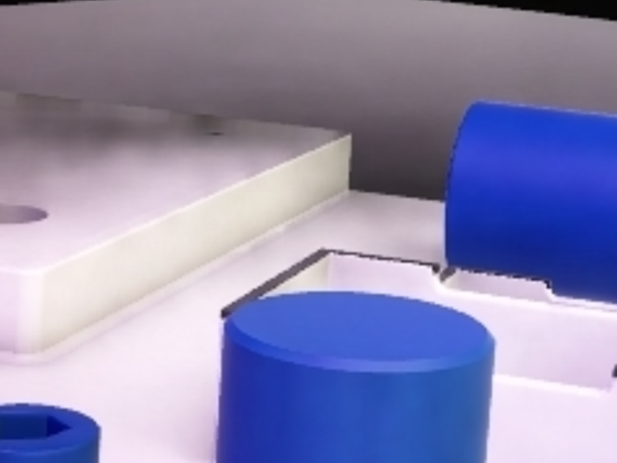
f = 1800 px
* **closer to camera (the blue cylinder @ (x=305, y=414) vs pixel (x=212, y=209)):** The blue cylinder @ (x=305, y=414)
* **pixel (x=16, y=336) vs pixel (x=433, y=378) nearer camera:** Pixel (x=433, y=378)
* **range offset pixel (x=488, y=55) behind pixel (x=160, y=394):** 483 mm
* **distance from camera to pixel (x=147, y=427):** 238 mm
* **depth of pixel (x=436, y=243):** 356 mm
